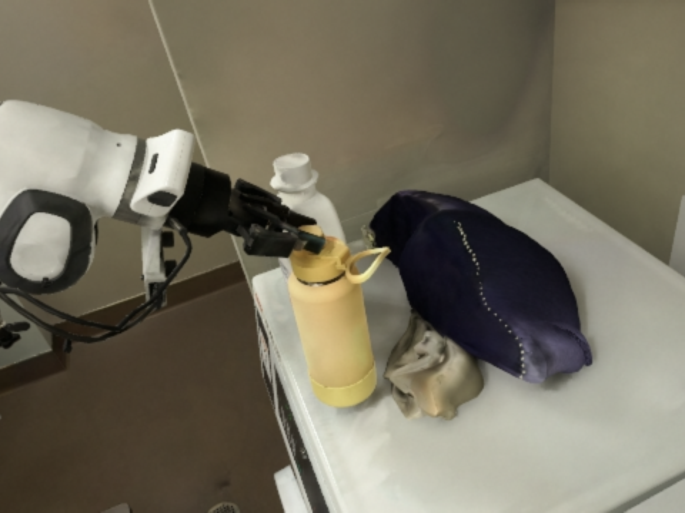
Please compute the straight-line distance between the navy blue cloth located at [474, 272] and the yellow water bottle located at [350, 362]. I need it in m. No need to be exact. 0.2
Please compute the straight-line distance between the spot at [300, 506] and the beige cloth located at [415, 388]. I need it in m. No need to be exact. 0.4
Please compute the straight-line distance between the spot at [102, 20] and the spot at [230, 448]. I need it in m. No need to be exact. 1.7
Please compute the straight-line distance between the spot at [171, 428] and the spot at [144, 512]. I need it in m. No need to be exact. 0.4
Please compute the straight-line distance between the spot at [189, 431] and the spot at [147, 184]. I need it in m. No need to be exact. 2.0
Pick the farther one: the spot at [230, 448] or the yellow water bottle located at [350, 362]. spot at [230, 448]
